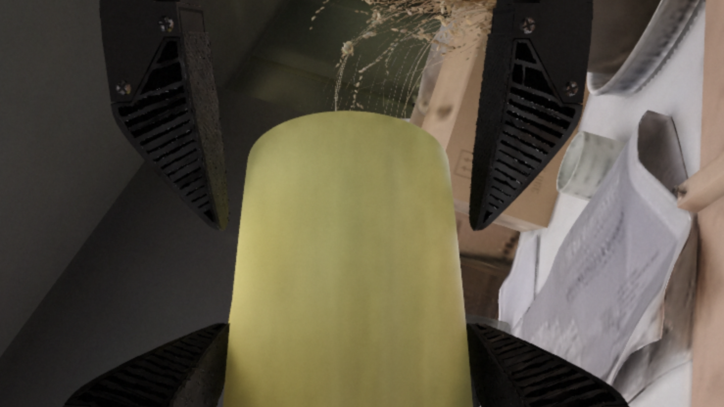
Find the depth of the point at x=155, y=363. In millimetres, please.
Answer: 131 mm
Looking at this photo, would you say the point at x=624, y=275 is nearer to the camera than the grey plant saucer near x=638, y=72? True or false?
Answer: true
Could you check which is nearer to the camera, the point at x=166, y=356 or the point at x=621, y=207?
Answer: the point at x=166, y=356
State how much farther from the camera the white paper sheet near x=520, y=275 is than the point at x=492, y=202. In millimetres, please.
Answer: 724 mm
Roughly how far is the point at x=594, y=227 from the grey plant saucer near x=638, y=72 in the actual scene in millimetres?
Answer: 210 mm
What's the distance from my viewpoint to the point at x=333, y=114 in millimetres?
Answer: 152 mm
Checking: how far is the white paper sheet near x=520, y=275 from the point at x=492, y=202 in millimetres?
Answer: 780 mm
